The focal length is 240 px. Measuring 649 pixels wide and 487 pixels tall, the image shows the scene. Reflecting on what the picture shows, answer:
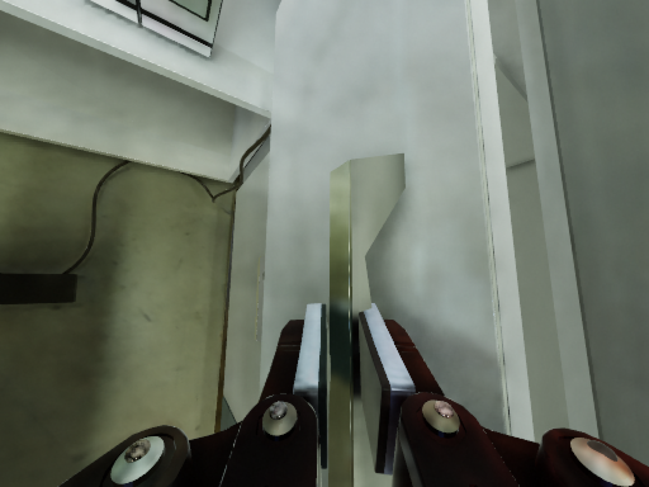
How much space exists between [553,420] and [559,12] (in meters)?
0.562

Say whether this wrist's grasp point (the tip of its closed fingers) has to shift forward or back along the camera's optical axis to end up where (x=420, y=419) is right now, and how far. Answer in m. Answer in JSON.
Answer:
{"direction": "back", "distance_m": 0.045}

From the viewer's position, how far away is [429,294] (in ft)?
0.262

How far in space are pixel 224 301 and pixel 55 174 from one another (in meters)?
0.556

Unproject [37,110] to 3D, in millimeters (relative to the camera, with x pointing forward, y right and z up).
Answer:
(538, -655, 302)

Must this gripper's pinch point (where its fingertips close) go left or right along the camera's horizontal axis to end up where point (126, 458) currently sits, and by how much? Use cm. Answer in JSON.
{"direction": "left", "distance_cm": 3.1}

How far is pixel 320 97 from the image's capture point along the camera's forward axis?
0.157 metres

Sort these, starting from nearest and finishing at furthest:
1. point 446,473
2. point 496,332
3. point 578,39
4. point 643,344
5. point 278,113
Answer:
point 446,473
point 496,332
point 643,344
point 578,39
point 278,113

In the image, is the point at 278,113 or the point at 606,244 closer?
the point at 606,244

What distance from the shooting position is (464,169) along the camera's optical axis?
0.074 meters

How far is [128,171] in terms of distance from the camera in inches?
27.54

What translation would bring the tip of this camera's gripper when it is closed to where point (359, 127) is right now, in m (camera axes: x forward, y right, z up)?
(0.037, 0.012, 0.089)

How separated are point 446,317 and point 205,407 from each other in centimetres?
92.4

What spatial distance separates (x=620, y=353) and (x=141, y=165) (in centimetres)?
96.2

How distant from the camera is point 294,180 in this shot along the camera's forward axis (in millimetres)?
179

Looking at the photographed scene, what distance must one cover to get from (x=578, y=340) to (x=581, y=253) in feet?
0.203

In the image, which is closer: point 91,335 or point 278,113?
point 278,113

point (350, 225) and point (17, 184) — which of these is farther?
point (17, 184)

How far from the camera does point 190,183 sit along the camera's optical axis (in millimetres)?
789

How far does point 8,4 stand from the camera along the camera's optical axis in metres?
0.273

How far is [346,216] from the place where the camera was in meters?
0.076

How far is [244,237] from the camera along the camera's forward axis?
66.0cm

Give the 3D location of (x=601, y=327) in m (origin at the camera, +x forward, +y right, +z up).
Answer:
(0.097, 0.113, -0.034)

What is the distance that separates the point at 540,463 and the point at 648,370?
0.104 m

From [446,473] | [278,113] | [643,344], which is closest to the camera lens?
[446,473]

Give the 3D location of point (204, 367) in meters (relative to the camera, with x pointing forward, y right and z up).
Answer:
(0.751, -0.381, -0.393)

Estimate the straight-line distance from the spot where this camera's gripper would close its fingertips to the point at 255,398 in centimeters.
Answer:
50.7
